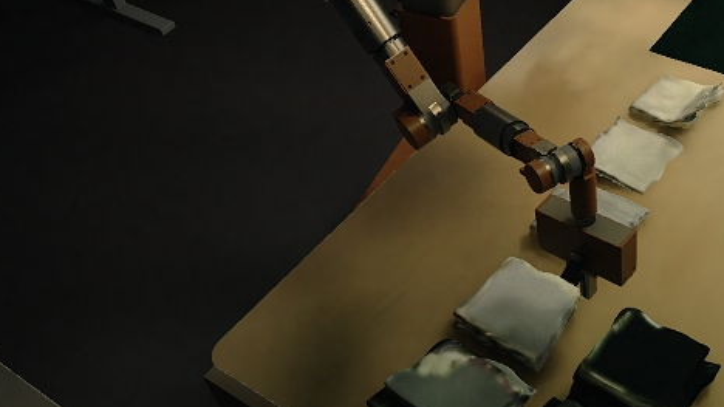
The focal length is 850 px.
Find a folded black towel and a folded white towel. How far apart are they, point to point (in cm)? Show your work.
Folded black towel: at (648, 384), depth: about 126.5 cm
Folded white towel: at (613, 149), depth: about 168.2 cm
Gap across the image: about 39.1 cm
Depth gap = 168.2 - 126.5 = 41.7 cm
Distance = sqrt(gap across the image^2 + depth gap^2) = sqrt(39.1^2 + 41.7^2) = 57.2 cm
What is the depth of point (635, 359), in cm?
130.4
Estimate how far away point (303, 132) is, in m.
2.971
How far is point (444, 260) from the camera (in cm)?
154.3
